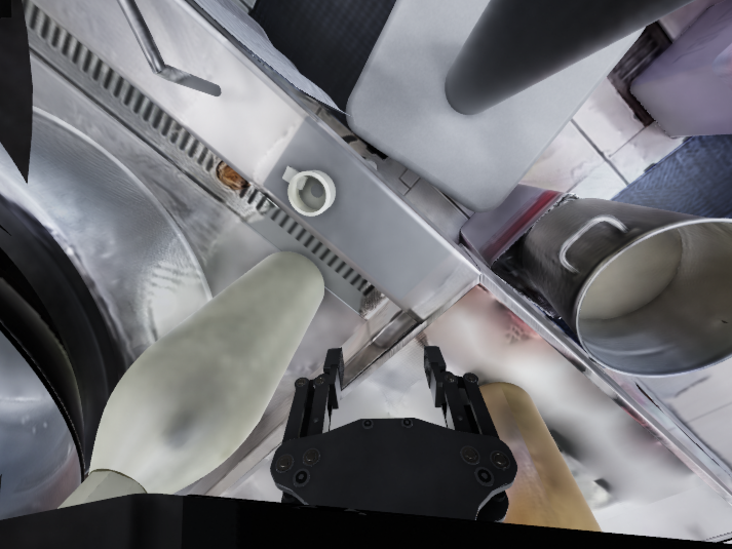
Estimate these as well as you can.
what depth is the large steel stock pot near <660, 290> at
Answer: about 55.7 centimetres
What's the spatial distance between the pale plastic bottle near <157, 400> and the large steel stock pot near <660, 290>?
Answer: about 80.4 centimetres
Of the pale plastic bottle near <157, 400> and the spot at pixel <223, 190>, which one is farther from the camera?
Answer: the spot at pixel <223, 190>
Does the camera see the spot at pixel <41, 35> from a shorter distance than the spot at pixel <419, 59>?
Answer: yes
